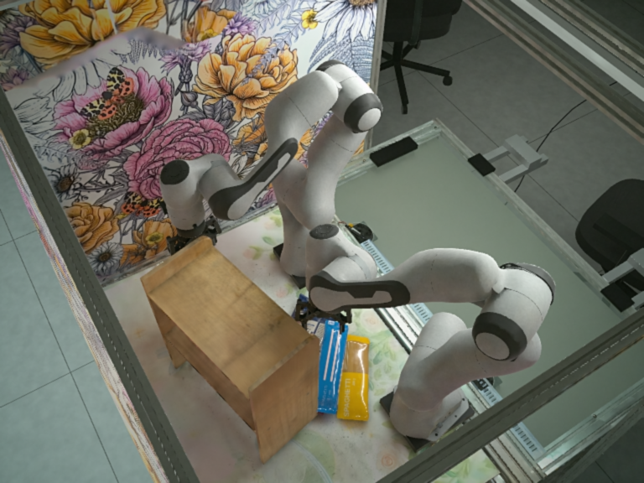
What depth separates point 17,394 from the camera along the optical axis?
8.796 ft

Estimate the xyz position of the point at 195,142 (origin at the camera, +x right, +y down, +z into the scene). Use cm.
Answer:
(-37.2, -29.3, 193.7)

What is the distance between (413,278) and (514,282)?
7.65 inches

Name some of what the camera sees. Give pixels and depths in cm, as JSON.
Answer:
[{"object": "wooden shelf", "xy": [247, 358], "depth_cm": 147.1}]

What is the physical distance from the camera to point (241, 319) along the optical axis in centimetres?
152.9

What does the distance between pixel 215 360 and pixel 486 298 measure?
0.610 m

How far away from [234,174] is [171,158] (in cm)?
44.6

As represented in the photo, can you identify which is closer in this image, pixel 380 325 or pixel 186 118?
pixel 186 118

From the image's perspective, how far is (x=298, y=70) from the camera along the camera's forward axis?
6.445 feet

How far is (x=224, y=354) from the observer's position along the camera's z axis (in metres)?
1.477

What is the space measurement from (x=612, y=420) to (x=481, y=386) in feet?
1.216

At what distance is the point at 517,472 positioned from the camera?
1.755m

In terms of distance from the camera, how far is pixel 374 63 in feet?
6.975

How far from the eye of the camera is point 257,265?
2.133 metres

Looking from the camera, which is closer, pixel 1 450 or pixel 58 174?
pixel 58 174

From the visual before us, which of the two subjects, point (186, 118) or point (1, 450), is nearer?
point (186, 118)

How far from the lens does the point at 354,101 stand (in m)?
1.580

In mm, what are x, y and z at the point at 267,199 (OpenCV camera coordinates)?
(-192, -147, 2331)
